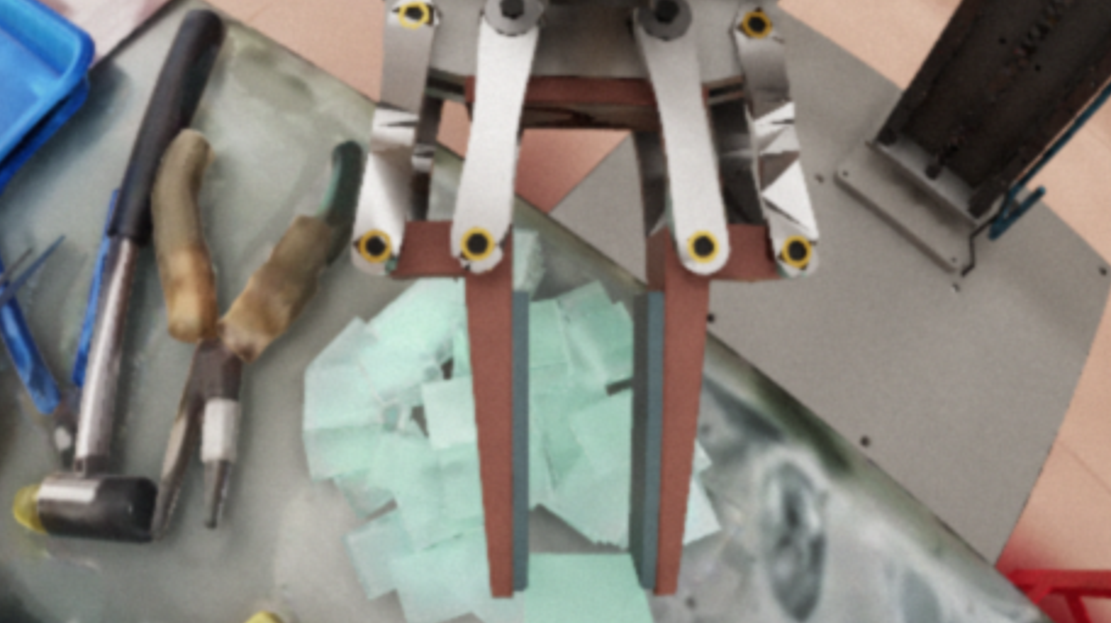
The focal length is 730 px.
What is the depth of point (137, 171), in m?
0.264
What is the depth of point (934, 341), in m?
0.650
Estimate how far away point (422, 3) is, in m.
0.121
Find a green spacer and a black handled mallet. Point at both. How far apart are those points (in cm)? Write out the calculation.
Green spacer: pixel (568, 604), depth: about 13.6 cm
Black handled mallet: pixel (186, 69), depth: about 28.1 cm
Offset across the image: about 24.9 cm
Depth offset = 28.1 - 13.6 = 14.5 cm
Straight-line distance = sqrt(offset across the image^2 + depth offset^2) = sqrt(24.9^2 + 14.5^2) = 28.8 cm
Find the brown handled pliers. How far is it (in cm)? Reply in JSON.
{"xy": [305, 237], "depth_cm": 25.1}
